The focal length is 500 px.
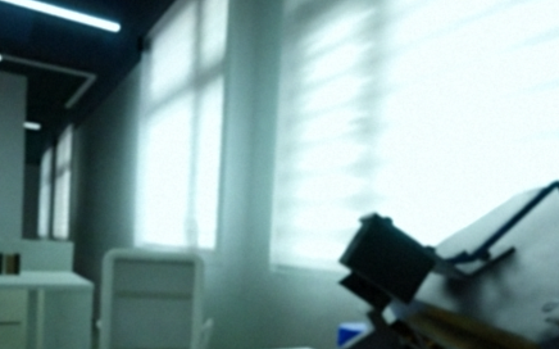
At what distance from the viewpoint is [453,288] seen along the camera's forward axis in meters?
0.15

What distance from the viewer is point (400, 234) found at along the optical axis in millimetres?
147

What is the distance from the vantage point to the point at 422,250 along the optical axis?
0.479 feet

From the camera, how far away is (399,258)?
14.7cm

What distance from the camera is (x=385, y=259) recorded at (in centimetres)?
14.7

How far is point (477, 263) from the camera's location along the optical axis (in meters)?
0.15

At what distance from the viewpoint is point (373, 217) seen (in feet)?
0.48

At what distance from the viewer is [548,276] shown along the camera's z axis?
0.11 metres
